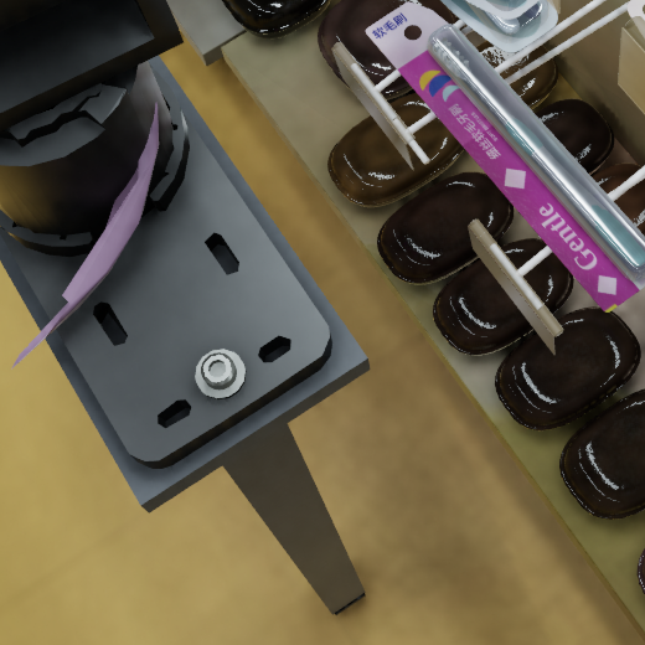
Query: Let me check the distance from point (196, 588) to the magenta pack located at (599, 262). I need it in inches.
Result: Approx. 32.6 in
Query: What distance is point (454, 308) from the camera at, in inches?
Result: Approx. 53.1 in
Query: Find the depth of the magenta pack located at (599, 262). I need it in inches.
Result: Approx. 29.0 in
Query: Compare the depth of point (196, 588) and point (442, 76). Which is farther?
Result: Point (196, 588)
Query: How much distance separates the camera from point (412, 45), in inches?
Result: Approx. 31.1 in
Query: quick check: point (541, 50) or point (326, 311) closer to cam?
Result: Point (326, 311)
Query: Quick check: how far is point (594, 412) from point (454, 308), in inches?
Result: Approx. 7.0 in
